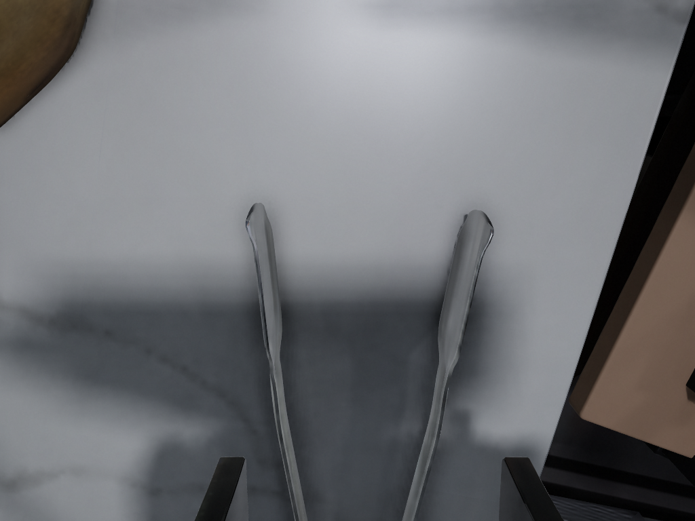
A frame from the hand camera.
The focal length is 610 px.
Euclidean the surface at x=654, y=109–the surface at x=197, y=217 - 6.3in
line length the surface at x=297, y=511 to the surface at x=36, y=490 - 4.2in
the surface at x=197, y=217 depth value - 8.4in
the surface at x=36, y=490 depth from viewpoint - 9.3in
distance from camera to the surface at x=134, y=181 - 8.3in
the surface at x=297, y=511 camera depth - 8.5in
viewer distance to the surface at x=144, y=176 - 8.3in
